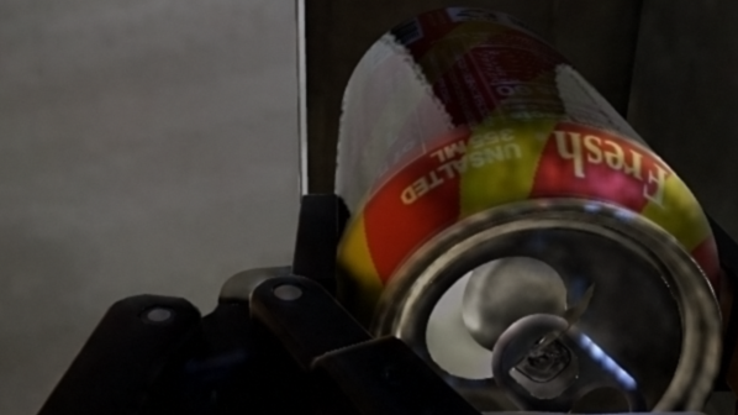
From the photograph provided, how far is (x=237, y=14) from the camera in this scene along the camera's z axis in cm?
37.0

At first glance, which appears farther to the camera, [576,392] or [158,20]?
[158,20]

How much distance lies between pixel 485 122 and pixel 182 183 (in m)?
0.291

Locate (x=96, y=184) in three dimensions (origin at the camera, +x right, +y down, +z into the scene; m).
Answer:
(-0.134, -0.011, 0.399)

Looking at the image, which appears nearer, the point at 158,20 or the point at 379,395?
the point at 379,395

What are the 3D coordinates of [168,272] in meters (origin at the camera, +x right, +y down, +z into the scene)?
(-0.103, 0.033, 0.419)

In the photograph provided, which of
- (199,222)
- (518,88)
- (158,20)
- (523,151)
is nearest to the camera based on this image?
(523,151)

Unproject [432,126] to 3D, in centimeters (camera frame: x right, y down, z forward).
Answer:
(1.1, -1.4, 13.8)

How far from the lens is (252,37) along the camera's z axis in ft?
1.227

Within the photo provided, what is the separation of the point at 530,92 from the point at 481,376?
0.208 feet

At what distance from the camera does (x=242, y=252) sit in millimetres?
416

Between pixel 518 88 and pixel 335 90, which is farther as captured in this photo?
pixel 335 90

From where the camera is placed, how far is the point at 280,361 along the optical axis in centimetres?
11.9

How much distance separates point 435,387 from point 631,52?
1.096 m

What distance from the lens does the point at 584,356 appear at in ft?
0.407

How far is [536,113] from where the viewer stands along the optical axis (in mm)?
133

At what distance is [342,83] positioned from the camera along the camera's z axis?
1115 mm

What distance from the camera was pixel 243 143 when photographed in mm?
393

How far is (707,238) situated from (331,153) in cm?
103.0

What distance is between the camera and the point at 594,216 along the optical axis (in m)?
0.118

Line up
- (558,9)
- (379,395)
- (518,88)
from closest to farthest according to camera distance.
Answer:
(379,395) → (518,88) → (558,9)

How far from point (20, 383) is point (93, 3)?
0.700 ft
